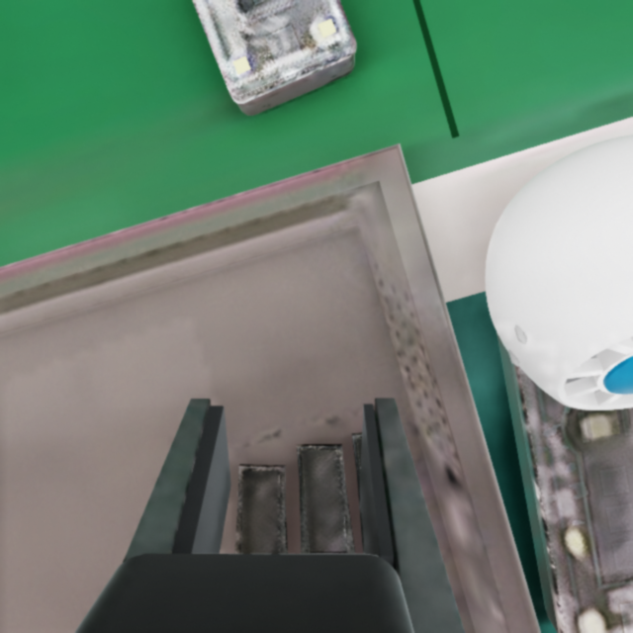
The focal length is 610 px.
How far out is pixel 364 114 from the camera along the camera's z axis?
0.214 m

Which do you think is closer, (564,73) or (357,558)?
(357,558)

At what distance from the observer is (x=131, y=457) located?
0.207m

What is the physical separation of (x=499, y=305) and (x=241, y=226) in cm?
8.2

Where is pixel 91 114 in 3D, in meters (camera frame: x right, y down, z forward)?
(-0.081, -0.073, 0.220)

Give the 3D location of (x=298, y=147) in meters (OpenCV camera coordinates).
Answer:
(-0.006, -0.060, 0.216)

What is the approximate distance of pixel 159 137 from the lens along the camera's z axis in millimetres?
218

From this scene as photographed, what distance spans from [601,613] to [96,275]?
0.603 ft

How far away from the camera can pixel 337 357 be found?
0.201 m

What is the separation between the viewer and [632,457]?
0.179m

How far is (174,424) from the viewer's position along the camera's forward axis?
0.206 metres

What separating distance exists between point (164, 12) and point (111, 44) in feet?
0.073

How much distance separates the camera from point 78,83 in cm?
21.9

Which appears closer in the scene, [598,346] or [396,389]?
[598,346]

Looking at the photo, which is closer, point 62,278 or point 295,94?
point 62,278

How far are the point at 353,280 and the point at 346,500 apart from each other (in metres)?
0.072

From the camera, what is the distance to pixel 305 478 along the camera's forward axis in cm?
20.1
